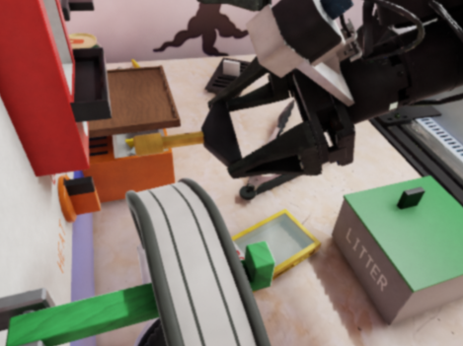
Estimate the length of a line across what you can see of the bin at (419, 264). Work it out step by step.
True size ≈ 15.1 cm
Opposite edges: (384, 185), (456, 300)
Size in pixels = √((456 - 384)² + (300 - 185)²) = 136 px
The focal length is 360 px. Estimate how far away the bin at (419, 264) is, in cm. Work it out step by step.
Distance from the camera = focal length × true size / size in pixels = 360 × 15.1 / 136 = 40.0 cm
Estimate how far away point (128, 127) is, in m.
0.42
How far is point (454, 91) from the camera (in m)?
0.82
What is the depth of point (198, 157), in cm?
57.5
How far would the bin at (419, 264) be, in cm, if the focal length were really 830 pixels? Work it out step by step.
Distance from the camera = focal length × true size / size in pixels = 830 × 15.1 / 136 = 92.2 cm
